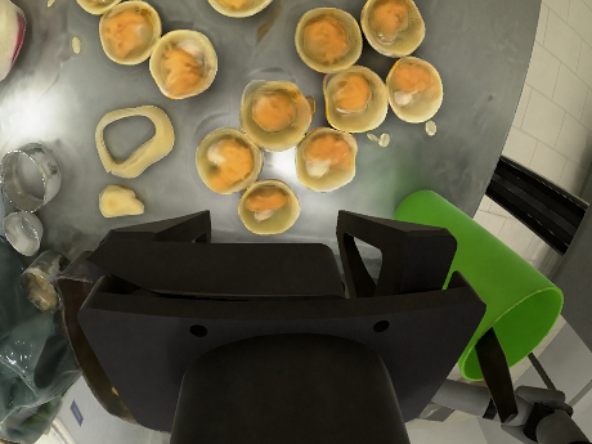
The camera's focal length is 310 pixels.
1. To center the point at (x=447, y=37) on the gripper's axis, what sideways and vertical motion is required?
Right by 6.1 in; up by 4.7 in
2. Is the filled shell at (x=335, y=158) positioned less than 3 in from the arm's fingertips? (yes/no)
No
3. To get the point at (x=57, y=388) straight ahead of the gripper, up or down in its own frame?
Down
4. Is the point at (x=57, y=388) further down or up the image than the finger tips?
Down
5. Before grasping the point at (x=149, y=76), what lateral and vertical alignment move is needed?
Left by 3.9 in; up by 2.9 in
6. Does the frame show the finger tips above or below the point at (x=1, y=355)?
Above
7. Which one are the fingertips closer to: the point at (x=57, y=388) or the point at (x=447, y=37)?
The point at (x=447, y=37)
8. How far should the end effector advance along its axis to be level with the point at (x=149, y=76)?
4.3 in
